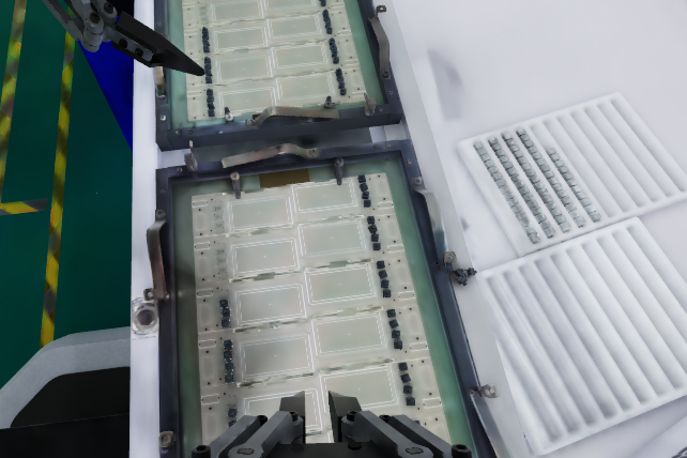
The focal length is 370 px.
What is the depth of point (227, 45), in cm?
40.7
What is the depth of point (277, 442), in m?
0.136
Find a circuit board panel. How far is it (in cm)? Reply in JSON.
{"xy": [203, 98], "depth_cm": 38.3}
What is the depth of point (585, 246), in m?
0.381
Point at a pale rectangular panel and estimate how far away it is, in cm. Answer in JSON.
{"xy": [363, 287], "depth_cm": 31.7}
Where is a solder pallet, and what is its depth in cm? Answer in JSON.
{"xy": [215, 132], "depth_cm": 35.8}
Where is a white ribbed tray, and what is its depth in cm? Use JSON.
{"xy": [619, 318], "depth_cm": 35.3}
